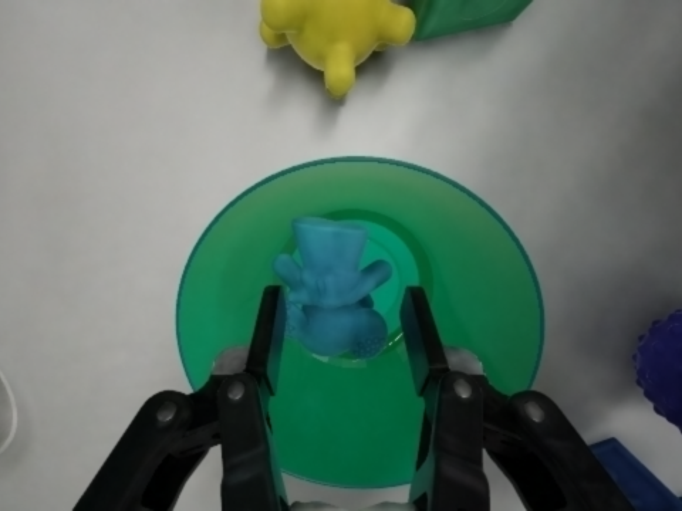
[request] Figure out whether the surface at column 243, row 78 or the surface at column 166, row 293 is nearer the camera.
a. the surface at column 243, row 78
b. the surface at column 166, row 293
[reply] a.
[request] Can you tell if the surface at column 98, row 307 is closer to the camera than the blue toy near column 347, row 288?
a. No
b. Yes
[reply] a.
[request] What's the distance to the surface at column 252, row 173 from the camera position?
a. 0.129 meters
b. 0.183 meters
[reply] b.
[request] For the surface at column 428, row 162 and the surface at column 34, row 420, whose distance to the camera is larger?
a. the surface at column 428, row 162
b. the surface at column 34, row 420
[reply] b.
[request] Roughly how far is the surface at column 243, row 78 from the blue toy near column 347, row 288 in the actual scene?
a. 0.671 meters
b. 0.236 meters
c. 0.398 meters
d. 0.140 meters
[reply] d.
